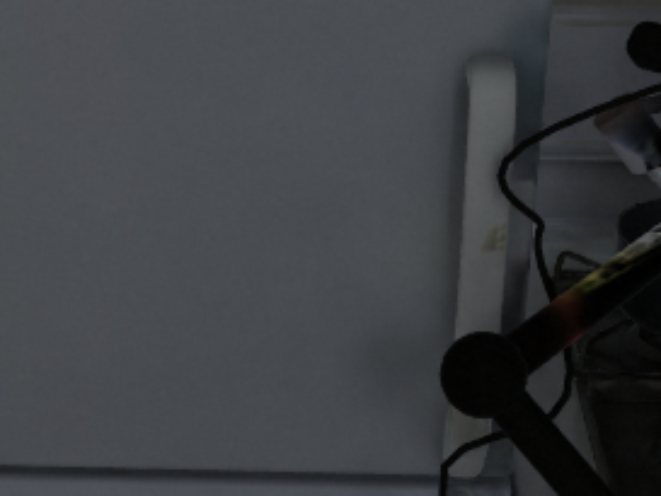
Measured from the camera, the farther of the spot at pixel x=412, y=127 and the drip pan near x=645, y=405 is the drip pan near x=645, y=405.
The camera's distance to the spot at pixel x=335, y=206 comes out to 120 centimetres.
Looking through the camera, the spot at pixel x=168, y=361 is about 125 centimetres away.
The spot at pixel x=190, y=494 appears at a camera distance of 130 centimetres.
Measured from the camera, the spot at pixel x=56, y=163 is 118 centimetres away.
